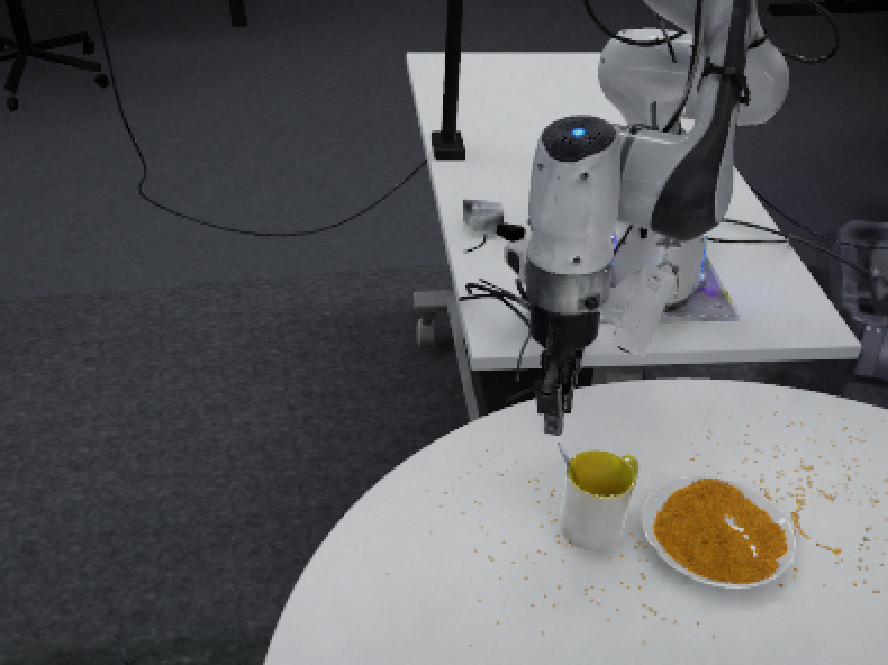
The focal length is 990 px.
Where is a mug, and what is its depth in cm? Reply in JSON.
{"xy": [603, 493], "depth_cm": 125.6}
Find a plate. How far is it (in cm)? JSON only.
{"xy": [653, 506], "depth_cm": 126.6}
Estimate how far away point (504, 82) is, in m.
2.242
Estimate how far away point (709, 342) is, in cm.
151.4
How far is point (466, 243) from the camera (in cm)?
170.7
